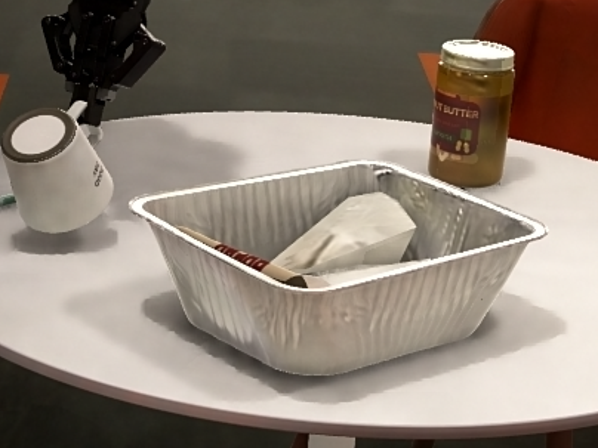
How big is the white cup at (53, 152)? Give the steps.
Physical span ≈ 11.9 cm
Edges: (41, 108), (76, 227)
Span in pixels = √((76 - 41)² + (227 - 108)²) = 124 px
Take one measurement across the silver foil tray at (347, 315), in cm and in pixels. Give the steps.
Physical span ≈ 33.7 cm
Edges: (177, 294), (547, 232)
Span in pixels = √((547 - 177)² + (294 - 232)²) = 375 px
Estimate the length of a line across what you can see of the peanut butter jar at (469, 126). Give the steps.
Physical span ≈ 13.7 cm
Edges: (463, 187), (476, 71)
Span in pixels = √((476 - 463)² + (187 - 71)²) = 117 px
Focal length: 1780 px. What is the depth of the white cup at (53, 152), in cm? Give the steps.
Distance from the camera = focal length · physical span / span in pixels = 1780 · 11.9 / 124 = 170.8 cm
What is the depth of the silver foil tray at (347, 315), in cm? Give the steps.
Distance from the camera = focal length · physical span / span in pixels = 1780 · 33.7 / 375 = 160.0 cm
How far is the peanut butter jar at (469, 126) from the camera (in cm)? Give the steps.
Distance from the camera = focal length · physical span / span in pixels = 1780 · 13.7 / 117 = 208.4 cm
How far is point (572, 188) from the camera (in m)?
2.091
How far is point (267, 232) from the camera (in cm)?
169.1
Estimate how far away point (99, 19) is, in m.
1.740
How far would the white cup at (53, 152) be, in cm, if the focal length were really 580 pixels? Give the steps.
Distance from the camera = focal length · physical span / span in pixels = 580 · 11.9 / 124 = 55.7 cm
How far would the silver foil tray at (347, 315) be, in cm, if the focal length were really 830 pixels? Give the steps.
Distance from the camera = focal length · physical span / span in pixels = 830 · 33.7 / 375 = 74.6 cm
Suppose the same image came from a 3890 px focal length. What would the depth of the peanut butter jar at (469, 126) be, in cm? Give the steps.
Distance from the camera = focal length · physical span / span in pixels = 3890 · 13.7 / 117 = 455.5 cm
